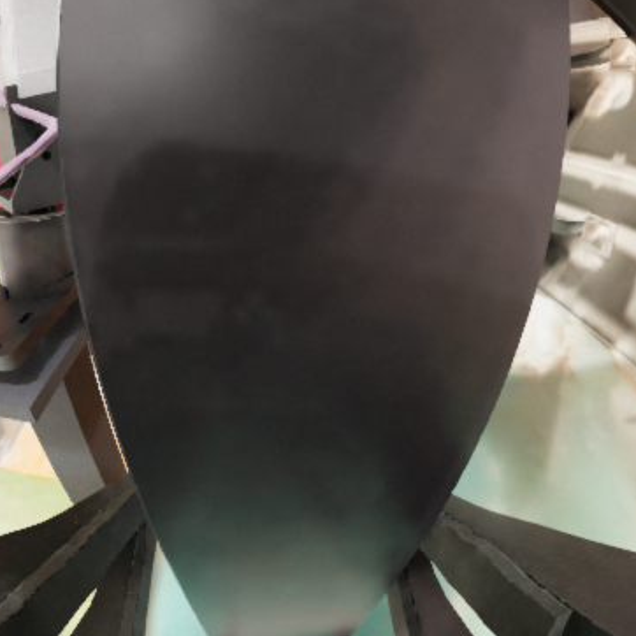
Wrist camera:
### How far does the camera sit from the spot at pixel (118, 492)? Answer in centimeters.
7 centimetres.

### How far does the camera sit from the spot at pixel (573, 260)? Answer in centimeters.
31 centimetres.

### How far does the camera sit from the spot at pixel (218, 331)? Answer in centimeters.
3 centimetres.

